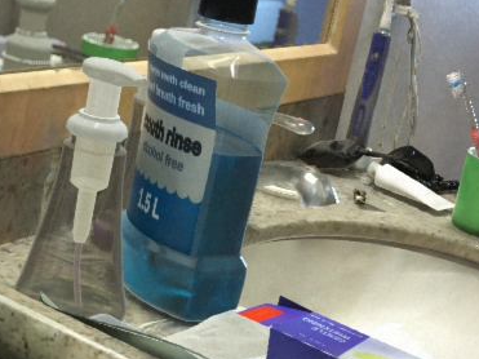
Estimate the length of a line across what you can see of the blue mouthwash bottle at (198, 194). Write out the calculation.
Real size ≈ 22.4 cm
Endpoints: (180, 318), (224, 22)
Size in the image = √((224 - 180)² + (318 - 22)²) = 299 px
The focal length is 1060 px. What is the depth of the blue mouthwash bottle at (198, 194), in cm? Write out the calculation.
Depth = focal length · real size / size in the image = 1060 · 22.4 / 299 = 79.4 cm
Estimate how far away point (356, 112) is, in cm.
133.7
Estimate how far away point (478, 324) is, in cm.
112.6
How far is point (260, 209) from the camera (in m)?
1.122
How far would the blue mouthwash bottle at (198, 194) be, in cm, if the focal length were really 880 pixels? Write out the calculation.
Depth = focal length · real size / size in the image = 880 · 22.4 / 299 = 65.9 cm
